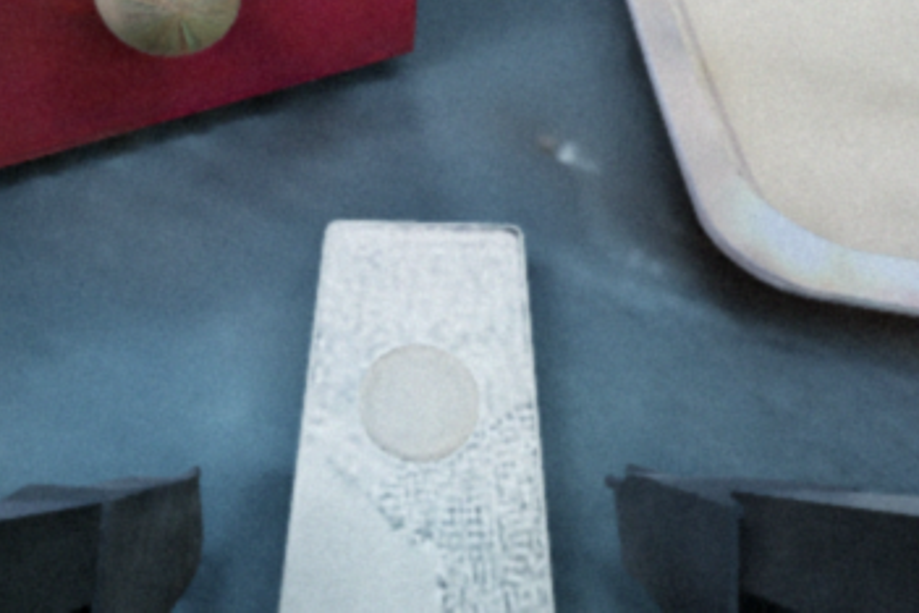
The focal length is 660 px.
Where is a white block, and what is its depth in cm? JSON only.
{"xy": [386, 520], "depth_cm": 9.3}
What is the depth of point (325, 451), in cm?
9.8
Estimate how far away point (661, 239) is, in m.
0.148
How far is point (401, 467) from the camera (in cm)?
9.7
